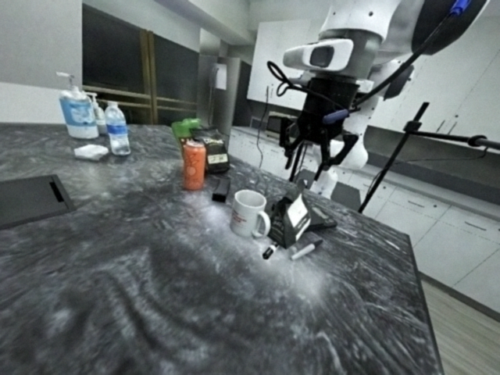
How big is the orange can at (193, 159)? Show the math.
True size ≈ 16.3 cm
Edges: (192, 190), (195, 141)
Size in pixels = sqrt((195 - 192)^2 + (190 - 141)^2) = 49 px
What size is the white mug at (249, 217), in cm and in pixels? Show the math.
True size ≈ 12.0 cm
Edges: (249, 236), (251, 190)
Size in pixels = sqrt((251 - 249)^2 + (236 - 190)^2) = 46 px
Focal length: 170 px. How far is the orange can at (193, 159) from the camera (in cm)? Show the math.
Distance = focal length * true size / size in pixels = 170 * 16.3 / 49 = 56.6 cm
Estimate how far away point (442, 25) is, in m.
0.189
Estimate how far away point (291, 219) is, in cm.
39.1
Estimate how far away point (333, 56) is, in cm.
22.0
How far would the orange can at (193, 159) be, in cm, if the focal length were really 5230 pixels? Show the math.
Distance = focal length * true size / size in pixels = 5230 * 16.3 / 49 = 1739.8 cm
